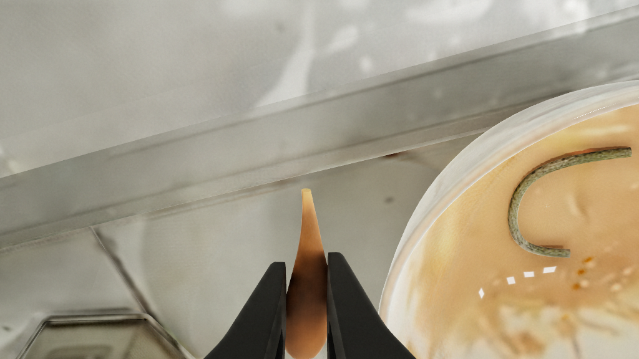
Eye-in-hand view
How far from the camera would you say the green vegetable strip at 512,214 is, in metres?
0.225 metres.
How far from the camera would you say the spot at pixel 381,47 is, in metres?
0.197 metres.
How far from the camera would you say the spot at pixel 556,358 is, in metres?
0.230 metres.
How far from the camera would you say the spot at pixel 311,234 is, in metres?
0.105 metres.
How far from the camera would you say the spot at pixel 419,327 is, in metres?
0.205 metres.
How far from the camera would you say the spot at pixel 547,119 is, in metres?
0.131 metres.
